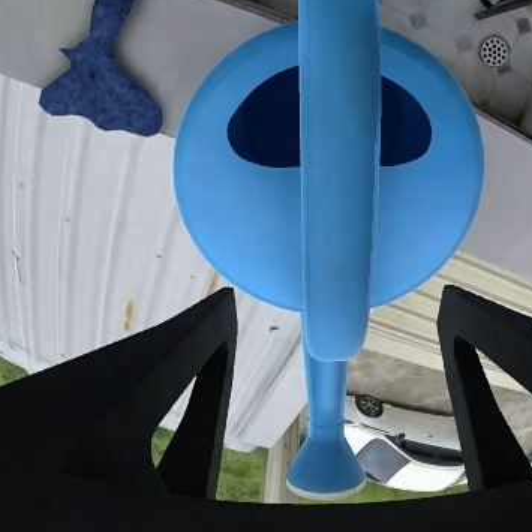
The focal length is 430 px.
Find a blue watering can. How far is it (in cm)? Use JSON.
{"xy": [330, 192], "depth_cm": 10.9}
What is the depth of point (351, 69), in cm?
9.9
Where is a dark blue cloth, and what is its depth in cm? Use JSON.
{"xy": [84, 83], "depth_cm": 26.2}
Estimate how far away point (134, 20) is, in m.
0.254
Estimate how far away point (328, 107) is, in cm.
10.2
